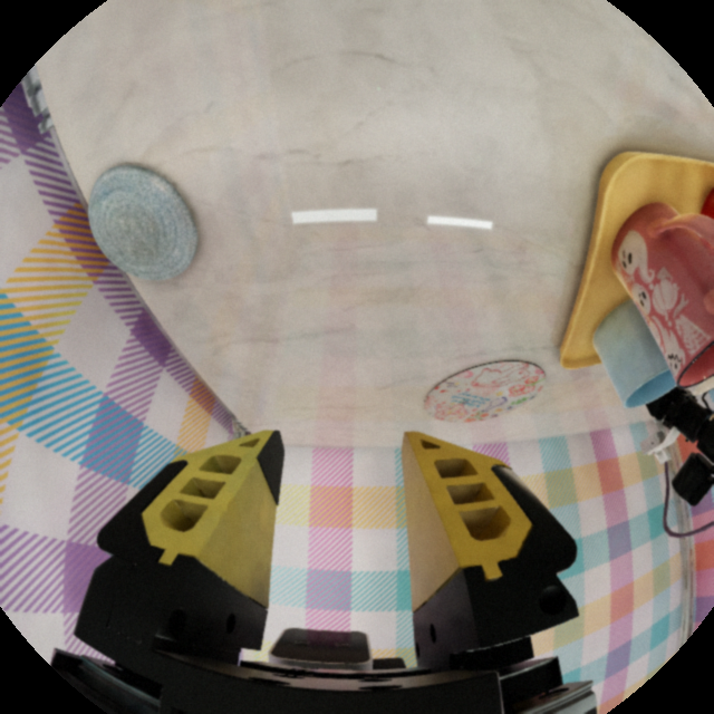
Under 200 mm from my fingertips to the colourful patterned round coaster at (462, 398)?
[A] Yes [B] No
B
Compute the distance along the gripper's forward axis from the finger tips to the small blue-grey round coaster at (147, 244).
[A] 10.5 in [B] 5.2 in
B
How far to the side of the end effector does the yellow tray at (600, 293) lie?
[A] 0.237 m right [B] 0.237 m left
A
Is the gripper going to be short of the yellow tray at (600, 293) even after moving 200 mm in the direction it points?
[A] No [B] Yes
A
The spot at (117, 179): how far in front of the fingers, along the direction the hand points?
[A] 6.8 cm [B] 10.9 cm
B
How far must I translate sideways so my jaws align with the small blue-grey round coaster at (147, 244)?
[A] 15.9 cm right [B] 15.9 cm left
B
